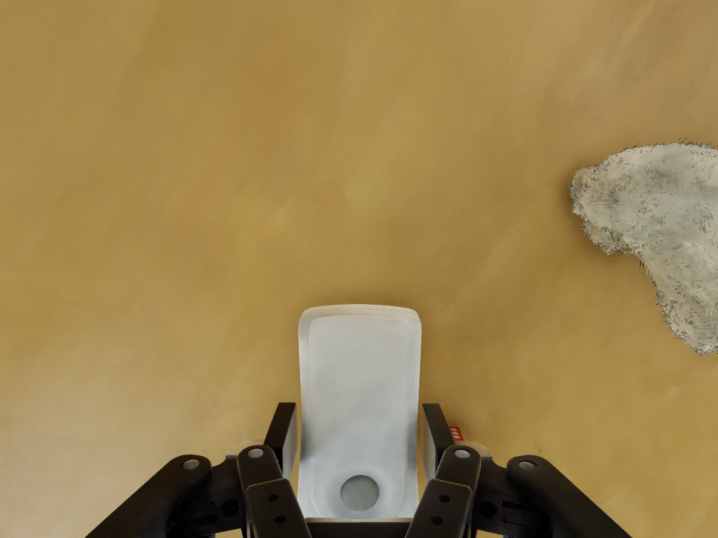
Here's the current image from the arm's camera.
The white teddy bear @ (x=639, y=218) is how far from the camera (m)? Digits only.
0.164
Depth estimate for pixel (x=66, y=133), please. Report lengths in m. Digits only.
0.227
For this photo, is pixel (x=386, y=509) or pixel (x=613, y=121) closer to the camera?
pixel (x=386, y=509)
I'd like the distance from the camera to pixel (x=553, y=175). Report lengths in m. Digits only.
0.229
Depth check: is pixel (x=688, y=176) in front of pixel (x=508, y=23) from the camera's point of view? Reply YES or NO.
YES.
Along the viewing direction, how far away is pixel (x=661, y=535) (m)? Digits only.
0.260
